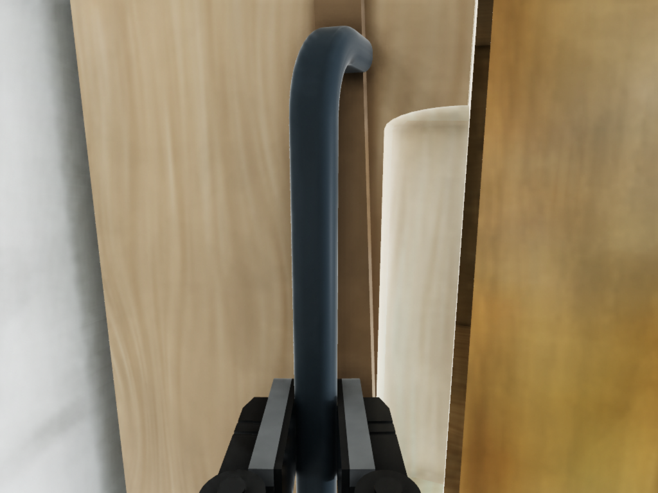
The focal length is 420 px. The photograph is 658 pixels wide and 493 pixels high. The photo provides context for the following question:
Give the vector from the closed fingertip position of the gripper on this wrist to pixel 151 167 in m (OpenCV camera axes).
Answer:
(-0.060, -0.076, 0.036)

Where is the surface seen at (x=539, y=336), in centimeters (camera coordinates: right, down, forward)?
(9.3, 4.0, 18.5)

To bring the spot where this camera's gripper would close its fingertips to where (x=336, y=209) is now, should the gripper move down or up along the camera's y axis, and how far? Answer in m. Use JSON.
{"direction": "up", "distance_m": 0.056}

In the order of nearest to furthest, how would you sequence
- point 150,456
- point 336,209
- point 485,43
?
1. point 336,209
2. point 150,456
3. point 485,43

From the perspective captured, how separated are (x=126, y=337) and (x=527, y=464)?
0.191 metres

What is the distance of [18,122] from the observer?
14.9 centimetres

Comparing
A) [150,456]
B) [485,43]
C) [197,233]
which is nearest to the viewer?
[197,233]

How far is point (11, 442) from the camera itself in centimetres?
15.5

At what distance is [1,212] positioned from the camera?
146 mm

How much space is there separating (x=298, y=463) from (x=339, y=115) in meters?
0.095

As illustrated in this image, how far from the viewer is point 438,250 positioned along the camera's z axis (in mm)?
131

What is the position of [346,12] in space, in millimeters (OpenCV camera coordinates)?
(5, -64, 113)

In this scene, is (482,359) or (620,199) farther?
(482,359)

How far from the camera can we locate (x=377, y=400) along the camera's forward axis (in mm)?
111

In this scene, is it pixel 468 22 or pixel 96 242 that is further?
pixel 96 242

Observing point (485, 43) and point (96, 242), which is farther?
point (485, 43)

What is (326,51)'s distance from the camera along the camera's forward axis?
3.50 inches

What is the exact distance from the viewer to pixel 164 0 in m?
0.134

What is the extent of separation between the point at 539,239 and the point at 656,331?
0.189 ft

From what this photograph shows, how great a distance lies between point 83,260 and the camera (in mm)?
178

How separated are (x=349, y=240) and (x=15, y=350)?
13.2 centimetres

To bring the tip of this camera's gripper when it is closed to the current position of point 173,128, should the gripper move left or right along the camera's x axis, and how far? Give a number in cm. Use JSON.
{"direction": "left", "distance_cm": 5.0}

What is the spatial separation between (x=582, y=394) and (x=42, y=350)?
22.6 cm

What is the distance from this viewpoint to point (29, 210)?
15.5cm

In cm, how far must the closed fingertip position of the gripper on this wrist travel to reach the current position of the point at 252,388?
4.7

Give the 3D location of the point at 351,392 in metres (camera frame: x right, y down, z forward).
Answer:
(0.006, 0.038, 0.108)

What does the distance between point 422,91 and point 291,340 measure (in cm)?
8.9
